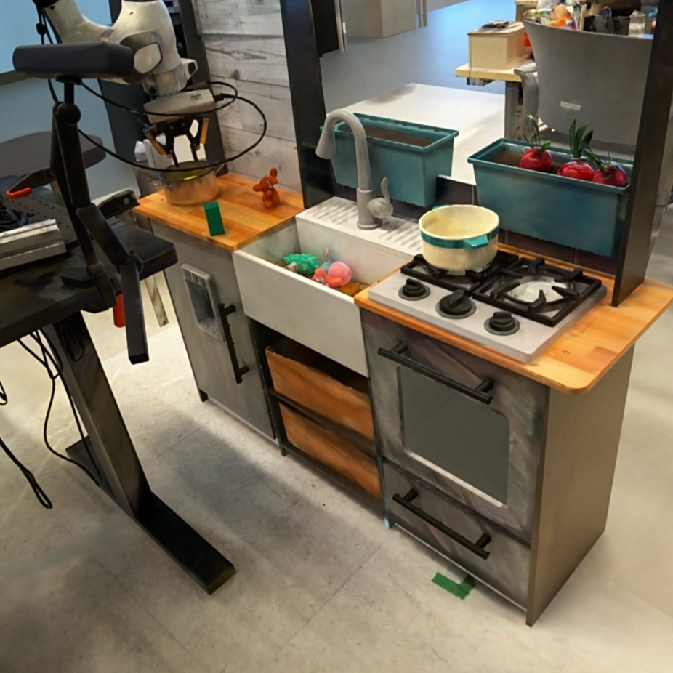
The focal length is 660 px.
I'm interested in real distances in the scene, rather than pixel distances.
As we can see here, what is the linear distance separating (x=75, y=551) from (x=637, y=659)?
43.59 inches

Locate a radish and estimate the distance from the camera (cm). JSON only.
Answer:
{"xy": [530, 160], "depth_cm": 100.5}

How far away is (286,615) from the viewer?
48.90 inches

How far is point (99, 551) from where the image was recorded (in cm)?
141.9

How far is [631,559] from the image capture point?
1.257 m

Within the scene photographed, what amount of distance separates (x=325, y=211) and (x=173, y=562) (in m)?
0.787

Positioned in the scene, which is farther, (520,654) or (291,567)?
(291,567)

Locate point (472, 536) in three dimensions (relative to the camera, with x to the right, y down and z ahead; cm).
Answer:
(24.0, 35.3, 116.8)

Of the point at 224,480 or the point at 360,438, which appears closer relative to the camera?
the point at 360,438

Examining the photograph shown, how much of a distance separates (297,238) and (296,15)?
1.391 ft

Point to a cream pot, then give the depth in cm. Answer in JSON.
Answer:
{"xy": [466, 246], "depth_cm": 97.4}

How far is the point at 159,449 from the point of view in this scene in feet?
5.460

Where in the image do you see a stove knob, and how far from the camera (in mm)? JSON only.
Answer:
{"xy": [460, 302], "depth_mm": 955}

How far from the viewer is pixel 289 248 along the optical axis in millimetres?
1374

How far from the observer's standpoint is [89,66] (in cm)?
63.9

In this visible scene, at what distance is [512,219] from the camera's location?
106.5 cm

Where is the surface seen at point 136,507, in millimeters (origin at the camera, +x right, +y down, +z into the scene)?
(-429, 366, 1425)

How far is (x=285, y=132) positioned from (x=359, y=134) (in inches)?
10.67

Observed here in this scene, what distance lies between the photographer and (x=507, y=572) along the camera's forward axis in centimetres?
114.3

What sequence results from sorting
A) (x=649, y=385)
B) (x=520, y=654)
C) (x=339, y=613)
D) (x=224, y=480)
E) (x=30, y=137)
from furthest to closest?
1. (x=30, y=137)
2. (x=649, y=385)
3. (x=224, y=480)
4. (x=339, y=613)
5. (x=520, y=654)
